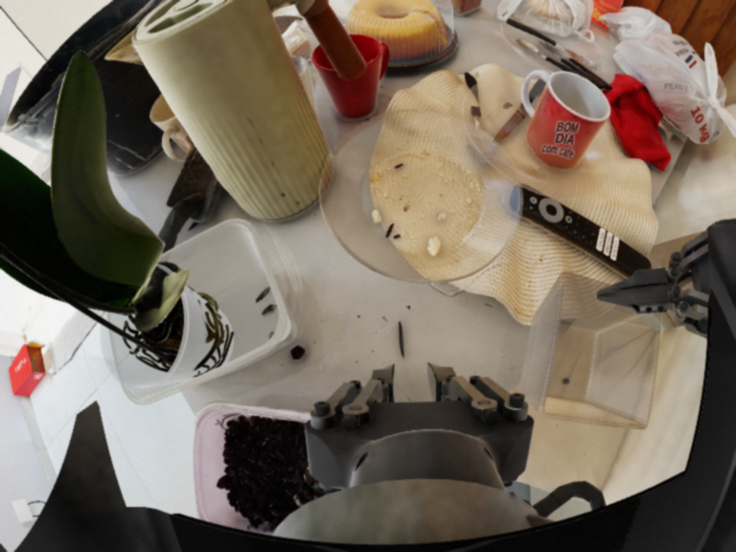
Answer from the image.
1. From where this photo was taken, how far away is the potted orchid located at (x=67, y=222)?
approx. 9.5 centimeters
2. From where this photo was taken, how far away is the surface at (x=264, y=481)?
approx. 26.0 centimeters
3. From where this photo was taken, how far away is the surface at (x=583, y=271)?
approx. 32.2 centimeters
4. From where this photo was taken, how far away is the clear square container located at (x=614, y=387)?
approx. 21.1 centimeters
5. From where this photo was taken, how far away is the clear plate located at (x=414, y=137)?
approx. 37.9 centimeters
